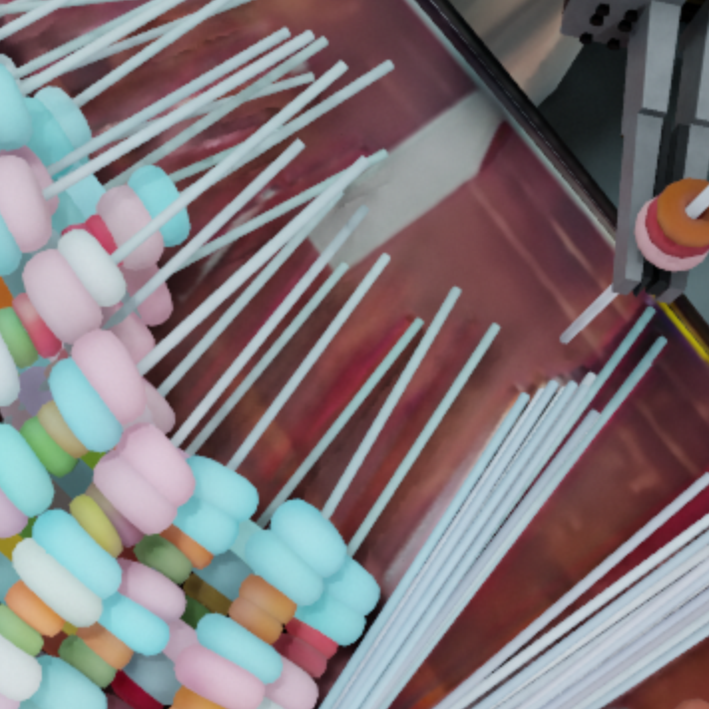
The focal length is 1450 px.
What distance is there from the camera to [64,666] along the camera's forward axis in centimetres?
41.0

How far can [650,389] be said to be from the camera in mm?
491

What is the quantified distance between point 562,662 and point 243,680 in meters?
0.107

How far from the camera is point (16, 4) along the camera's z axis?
471 millimetres

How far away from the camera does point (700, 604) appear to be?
468mm

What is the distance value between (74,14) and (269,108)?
0.077 m

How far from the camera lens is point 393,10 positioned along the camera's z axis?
0.513 metres

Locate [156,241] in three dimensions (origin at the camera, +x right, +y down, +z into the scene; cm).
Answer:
(-5.9, -3.3, 42.7)

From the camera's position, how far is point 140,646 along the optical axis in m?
0.412

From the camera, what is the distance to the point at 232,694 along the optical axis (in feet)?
1.350

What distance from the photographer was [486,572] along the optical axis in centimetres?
46.7

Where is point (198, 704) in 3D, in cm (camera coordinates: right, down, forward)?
(-4.4, 9.7, 41.4)

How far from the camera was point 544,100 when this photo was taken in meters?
1.216

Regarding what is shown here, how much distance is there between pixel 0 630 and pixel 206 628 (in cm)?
6.0

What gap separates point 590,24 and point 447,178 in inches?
4.09

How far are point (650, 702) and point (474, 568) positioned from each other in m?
0.068

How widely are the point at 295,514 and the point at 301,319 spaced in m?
0.071

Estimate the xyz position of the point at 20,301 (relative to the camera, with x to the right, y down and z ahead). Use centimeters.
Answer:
(-9.2, -1.5, 39.7)
